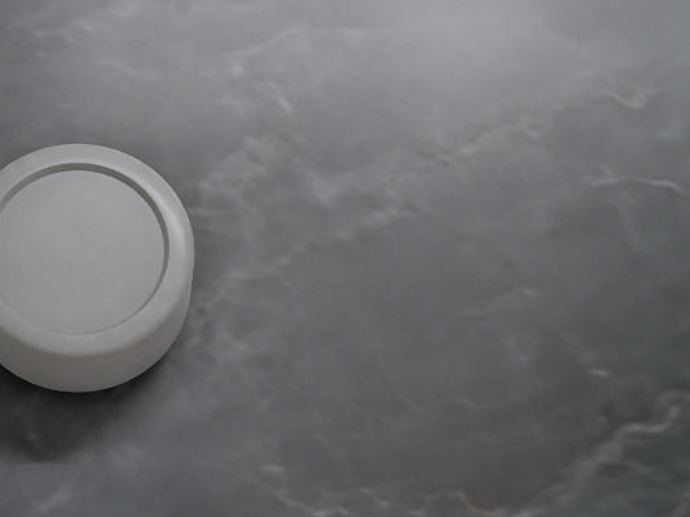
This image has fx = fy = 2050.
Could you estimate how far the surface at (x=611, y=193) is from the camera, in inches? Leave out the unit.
17.3
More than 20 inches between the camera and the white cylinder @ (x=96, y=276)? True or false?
False.
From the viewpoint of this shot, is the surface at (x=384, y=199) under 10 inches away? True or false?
False.
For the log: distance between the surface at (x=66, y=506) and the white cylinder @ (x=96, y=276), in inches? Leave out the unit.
1.8
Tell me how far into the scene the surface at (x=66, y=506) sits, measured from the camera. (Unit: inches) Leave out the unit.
15.9
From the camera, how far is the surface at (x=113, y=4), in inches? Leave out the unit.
17.5
